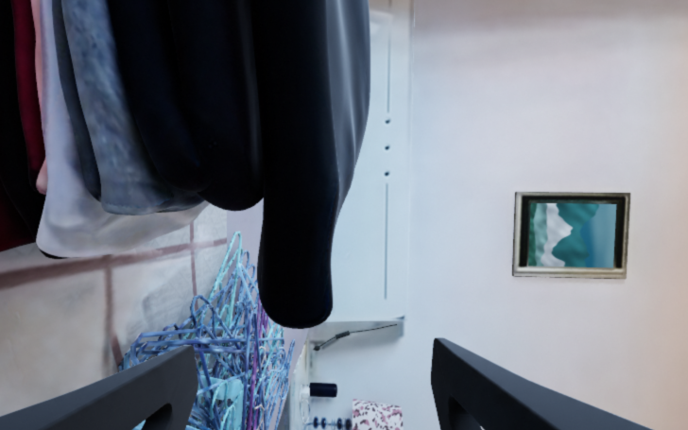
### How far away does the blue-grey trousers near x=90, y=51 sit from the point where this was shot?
12.5 centimetres

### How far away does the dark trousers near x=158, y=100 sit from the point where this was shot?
12.6 centimetres

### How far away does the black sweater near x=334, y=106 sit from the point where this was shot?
16.9 centimetres

